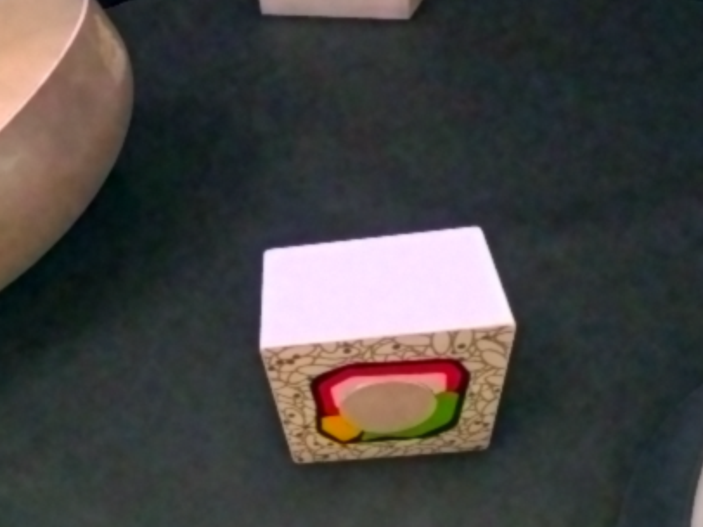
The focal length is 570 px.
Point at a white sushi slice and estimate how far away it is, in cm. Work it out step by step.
Pixel: (350, 370)
Opposite edges: (261, 355), (514, 335)
Size in pixels = √((514 − 261)² + (355 − 335)²) = 254 px
Physical size ≈ 3.6 cm
Depth = focal length × physical size ÷ size in pixels = 570 × 3.6 ÷ 254 = 8.1 cm
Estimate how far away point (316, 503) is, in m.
0.103
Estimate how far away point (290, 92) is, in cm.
20.8
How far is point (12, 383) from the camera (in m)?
0.132
